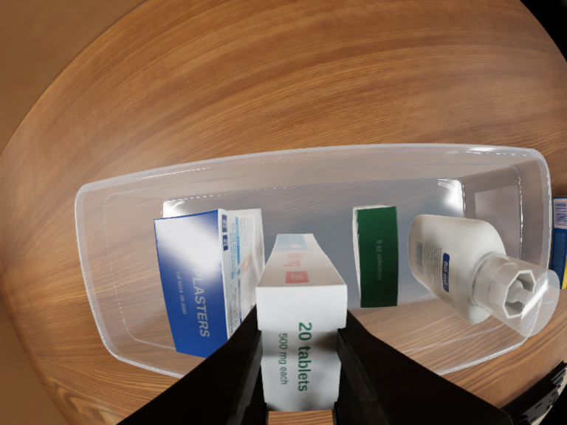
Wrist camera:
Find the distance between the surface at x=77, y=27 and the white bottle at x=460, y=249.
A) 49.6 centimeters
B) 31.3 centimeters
A)
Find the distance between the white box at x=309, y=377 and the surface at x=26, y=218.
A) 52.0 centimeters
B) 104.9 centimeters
A)
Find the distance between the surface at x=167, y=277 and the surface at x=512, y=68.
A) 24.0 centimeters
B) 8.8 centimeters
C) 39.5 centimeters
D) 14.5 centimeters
C)
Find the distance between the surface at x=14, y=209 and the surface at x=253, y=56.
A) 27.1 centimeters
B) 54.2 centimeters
B)
